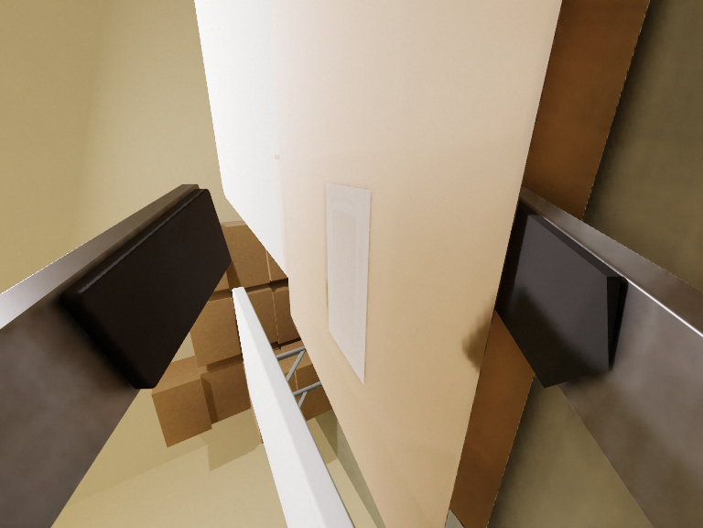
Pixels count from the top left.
**Not the pixel distance, the real one: how far is pixel 492,475 from pixel 533,483?**
The actual distance between pixel 492,475 and pixel 533,483 is close to 1.5 centimeters.

**What's the camera's distance to pixel 533,483?**
The z-distance from the camera to pixel 533,483 is 10.9 centimeters.

**Could you estimate how far pixel 452,266 is from the camera?**
The estimated depth of pixel 452,266 from the camera is 7.0 centimeters.

**Next: pixel 492,475 or pixel 254,117, which is closer to the camera?**
Measured from the camera, the closer of pixel 492,475 and pixel 254,117 is pixel 492,475.

